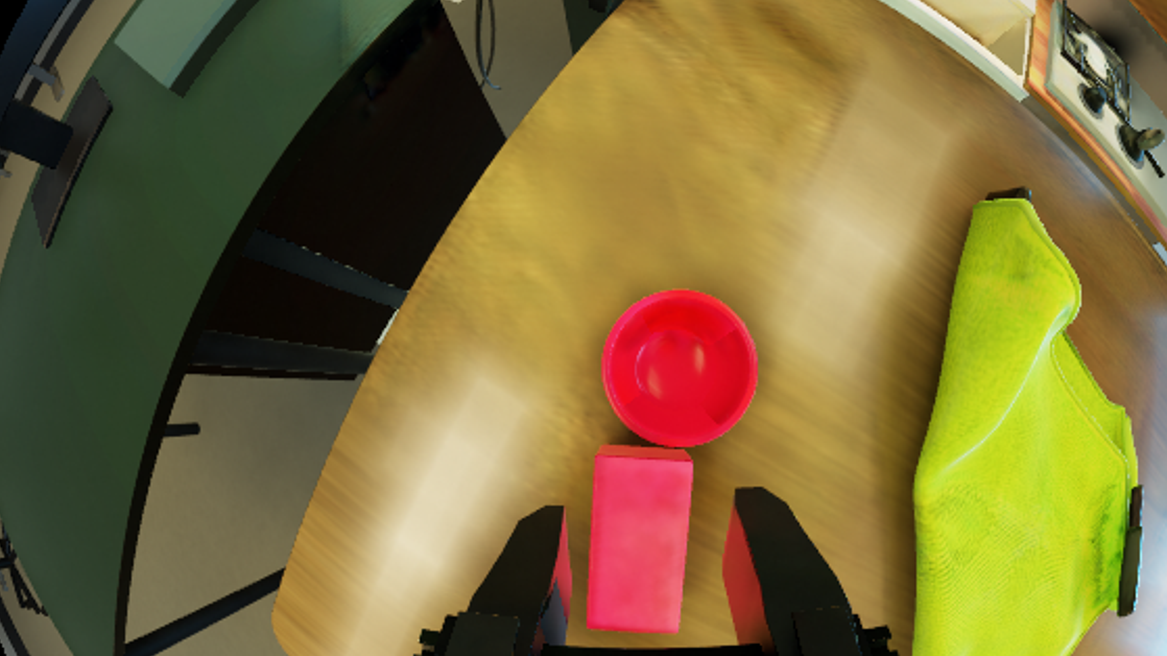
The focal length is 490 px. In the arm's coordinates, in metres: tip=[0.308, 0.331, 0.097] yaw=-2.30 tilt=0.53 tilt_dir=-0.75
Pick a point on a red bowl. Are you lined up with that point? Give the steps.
Red bowl: pixel (664, 366)
Going straight down, the gripper lands at: (647, 509)
Error right in the picture: about 0.006 m
Error up in the picture: about 0.043 m
Picture right, in the arm's axes = (cos(yaw), sin(yaw)) = (cos(-2.30), sin(-2.30)) = (-0.666, -0.746)
Picture up, in the arm's axes = (-sin(yaw), cos(yaw)) = (0.746, -0.666)
Move = error right * picture right + error up * picture up = 0.006 * (-0.666, -0.746) + 0.043 * (0.746, -0.666) = (0.028, -0.033) m
Target = tip + move = (0.308, 0.331) + (0.028, -0.033) = (0.336, 0.298) m
Length of the move = sqrt(0.028^2 + (-0.033)^2) = 0.043 m
Lined up (within 0.02 m)? 0.043 >= 0.02, so no
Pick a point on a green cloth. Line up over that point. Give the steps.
Green cloth: pixel (992, 529)
Going straight down, the gripper lands at: (647, 509)
Error right in the picture: about 0.145 m
Error up in the picture: about -0.026 m
Picture right, in the arm's axes = (cos(yaw), sin(yaw)) = (cos(-2.30), sin(-2.30)) = (-0.666, -0.746)
Picture up, in the arm's axes = (-sin(yaw), cos(yaw)) = (0.746, -0.666)
Move = error right * picture right + error up * picture up = 0.145 * (-0.666, -0.746) + (-0.026) * (0.746, -0.666) = (-0.116, -0.091) m
Target = tip + move = (0.308, 0.331) + (-0.116, -0.091) = (0.192, 0.240) m
Length of the move = sqrt((-0.116)^2 + (-0.091)^2) = 0.147 m
Lined up already (within 0.02 m)? 0.147 >= 0.02, so no
